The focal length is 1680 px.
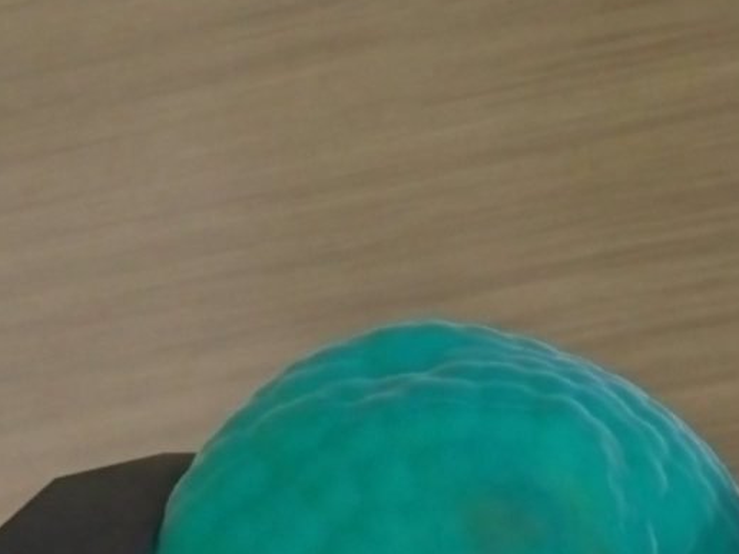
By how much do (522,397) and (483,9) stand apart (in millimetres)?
64

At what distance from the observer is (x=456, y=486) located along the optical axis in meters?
0.106

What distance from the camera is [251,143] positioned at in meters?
0.175

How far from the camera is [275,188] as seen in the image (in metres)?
0.176

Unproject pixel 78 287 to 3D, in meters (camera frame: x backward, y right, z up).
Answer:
(-0.183, -0.031, -0.001)

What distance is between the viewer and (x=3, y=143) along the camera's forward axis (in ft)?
0.580

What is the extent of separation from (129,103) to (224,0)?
0.015 m

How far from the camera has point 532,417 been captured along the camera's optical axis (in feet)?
0.364

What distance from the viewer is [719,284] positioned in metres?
0.177

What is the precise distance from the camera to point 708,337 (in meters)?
0.179

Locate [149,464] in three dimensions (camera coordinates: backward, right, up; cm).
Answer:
(-12.3, -1.6, -1.4)

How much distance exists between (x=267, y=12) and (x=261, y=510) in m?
0.073

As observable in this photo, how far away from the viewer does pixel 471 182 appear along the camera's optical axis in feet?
0.572

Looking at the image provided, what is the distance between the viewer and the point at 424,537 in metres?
0.105

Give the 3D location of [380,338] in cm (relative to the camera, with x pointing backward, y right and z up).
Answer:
(-12.4, 0.1, -0.5)

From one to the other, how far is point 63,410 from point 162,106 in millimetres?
37
